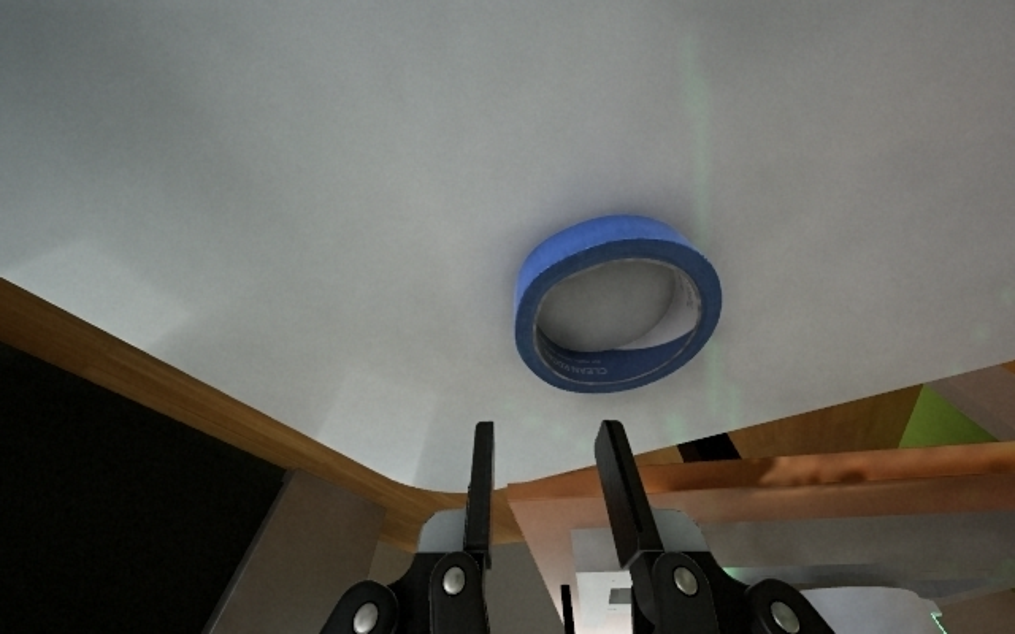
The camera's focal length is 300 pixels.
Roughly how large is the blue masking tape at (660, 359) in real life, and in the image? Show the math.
Real size ≈ 9.2 cm
Opposite edges: (513, 303), (721, 303)
Size in the image = 721 - 513 = 208 px
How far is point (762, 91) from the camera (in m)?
0.107
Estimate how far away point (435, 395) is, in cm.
21.8
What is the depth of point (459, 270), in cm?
15.3
